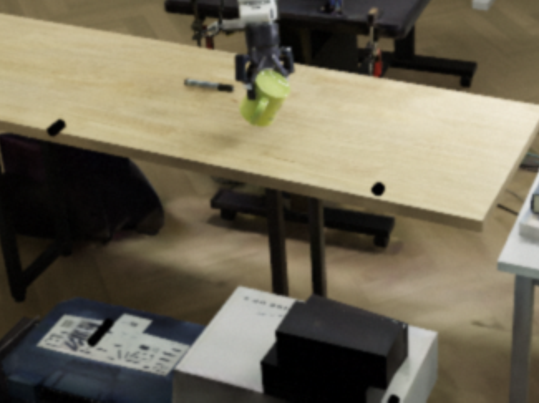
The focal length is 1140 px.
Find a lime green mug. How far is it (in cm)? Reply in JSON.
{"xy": [271, 90], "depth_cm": 247.7}
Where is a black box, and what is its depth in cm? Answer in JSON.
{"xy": [350, 349], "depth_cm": 190.3}
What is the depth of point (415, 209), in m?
2.306
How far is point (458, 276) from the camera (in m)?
3.209
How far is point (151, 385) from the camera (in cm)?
215.7
